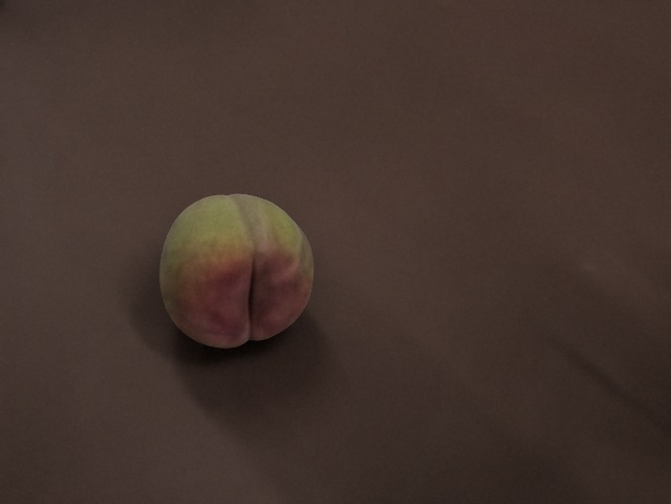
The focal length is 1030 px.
Estimate the distance from the camera to the spot at pixel (600, 66). Answer in a sentence.
Answer:
The depth is 742mm.
Determine whether the spot at pixel (106, 404) is positioned at a distance of less than 300mm from the camera. Return a boolean.
Answer:
False
Would the spot at pixel (76, 185) be farther from the viewpoint than the spot at pixel (505, 45)? Return a boolean.
Answer:
False
